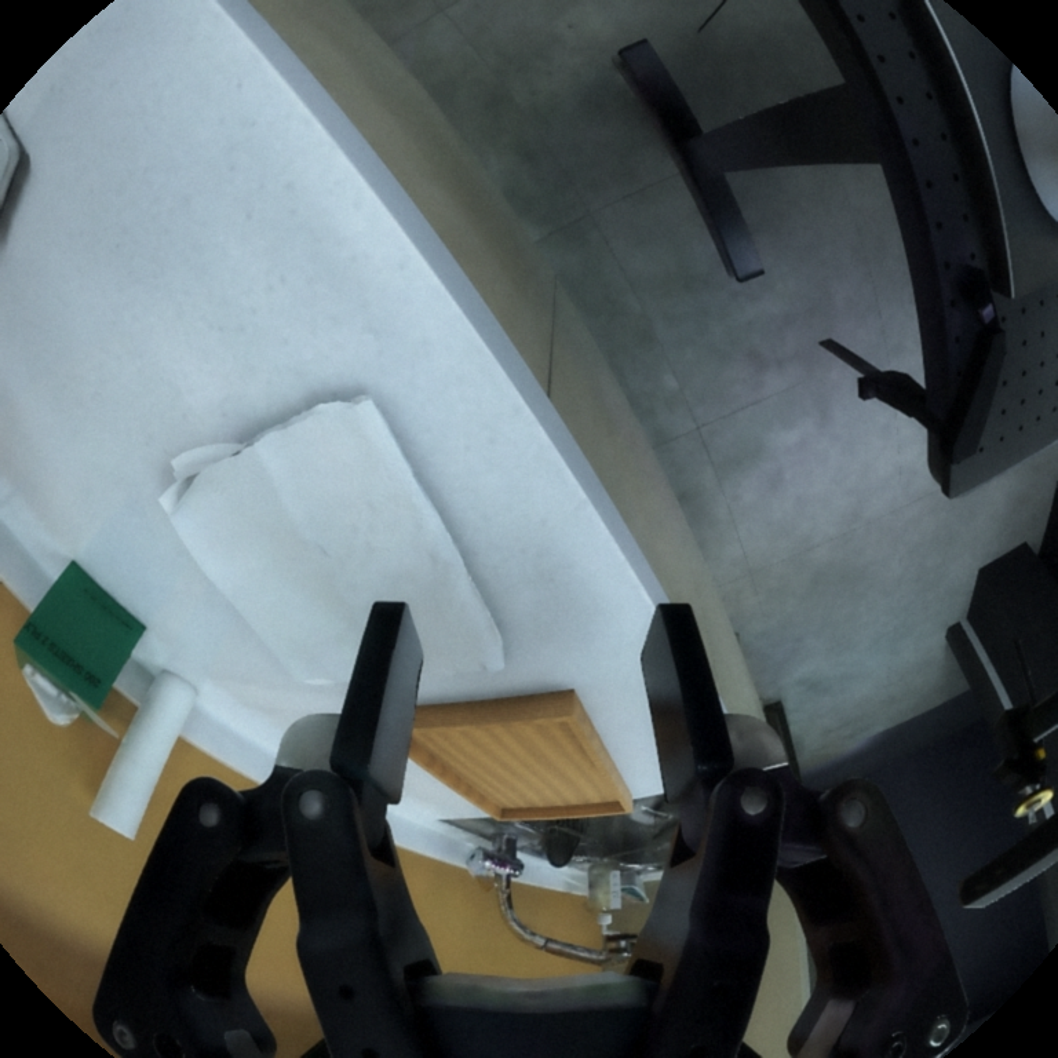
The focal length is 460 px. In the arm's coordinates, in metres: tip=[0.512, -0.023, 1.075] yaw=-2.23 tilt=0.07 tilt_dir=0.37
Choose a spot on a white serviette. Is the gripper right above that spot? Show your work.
White serviette: pixel (314, 510)
Spot straight below the gripper: (557, 245)
Offset right in the image ≈ -0.129 m
Offset up in the image ≈ -0.067 m
Image right, in the arm's axes = (cos(yaw), sin(yaw)) = (cos(-2.23), sin(-2.23)) = (-0.612, -0.790)
Image up, in the arm's axes = (-sin(yaw), cos(yaw)) = (0.790, -0.612)
Move = offset right × image right + offset up × image up = -0.129 × (-0.612, -0.790) + (-0.067) × (0.790, -0.612) = (0.026, 0.143) m
Goal = tip + move = (0.512, -0.023) + (0.026, 0.143) = (0.538, 0.120) m
Distance to move = √(0.026² + 0.143²) = 0.145 m
Lined up (within 0.02 m)? 0.145 ≥ 0.02, so no
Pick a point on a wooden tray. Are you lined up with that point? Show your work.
Wooden tray: pixel (573, 710)
Spot straight below the gripper: (557, 245)
Offset right in the image ≈ 0.027 m
Offset up in the image ≈ -0.246 m
Image right, in the arm's axes = (cos(yaw), sin(yaw)) = (cos(-2.23), sin(-2.23)) = (-0.612, -0.790)
Image up, in the arm's axes = (-sin(yaw), cos(yaw)) = (0.790, -0.612)
Move = offset right × image right + offset up × image up = 0.027 × (-0.612, -0.790) + (-0.246) × (0.790, -0.612) = (-0.211, 0.129) m
Goal = tip + move = (0.512, -0.023) + (-0.211, 0.129) = (0.301, 0.106) m
Distance to move = √((-0.211)² + 0.129²) = 0.247 m
Lined up (within 0.02 m)? 0.247 ≥ 0.02, so no
